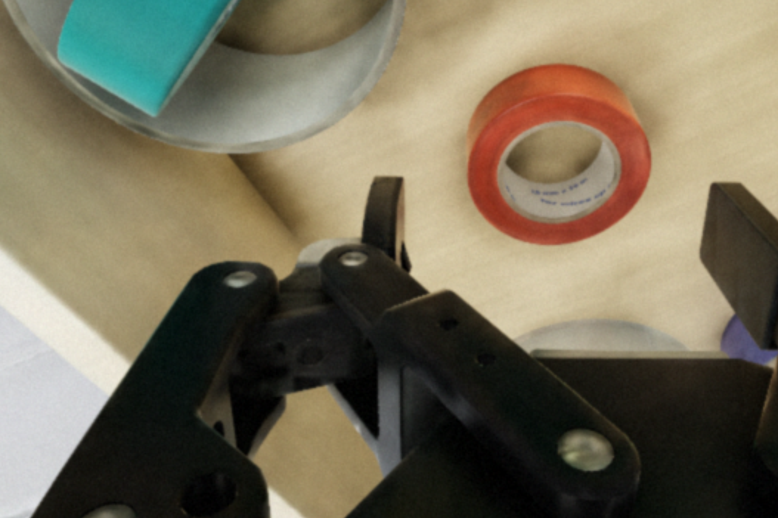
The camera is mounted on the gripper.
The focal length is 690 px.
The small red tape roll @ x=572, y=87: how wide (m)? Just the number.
0.05
